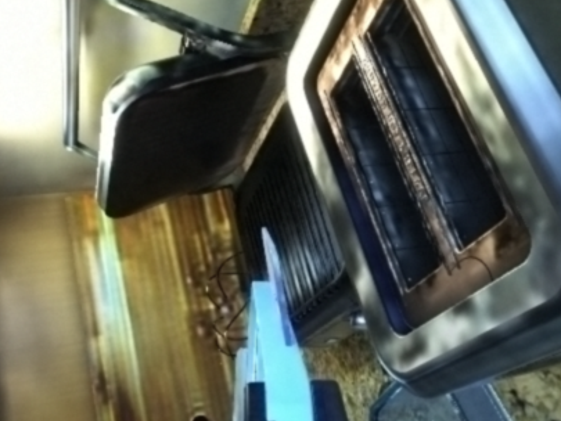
<question>Where along the depth axis is the point at (58,209), counting from the camera?
A. 102.6 centimetres
B. 150.7 centimetres
C. 221.6 centimetres</question>
<answer>A.</answer>
<question>Of the two, the point at (240,93) and the point at (547,385), which one is farther back?
A. the point at (547,385)
B. the point at (240,93)</question>
<answer>B.</answer>
<question>what is distance between the point at (58,209) and the point at (547,334)
A. 64.5 centimetres
B. 139.4 centimetres
C. 94.8 centimetres</question>
<answer>C.</answer>
<question>Which of the two, the point at (547,334) or the point at (111,395), is further from the camera?
A. the point at (111,395)
B. the point at (547,334)</question>
<answer>A.</answer>
<question>Find the real distance, not the image one, between the point at (240,93) and the point at (288,17).
A. 31.3 centimetres
B. 20.6 centimetres
C. 13.6 centimetres
D. 9.0 centimetres</question>
<answer>C.</answer>
<question>the depth at the point at (288,17)?
A. 130.8 centimetres
B. 74.1 centimetres</question>
<answer>B.</answer>
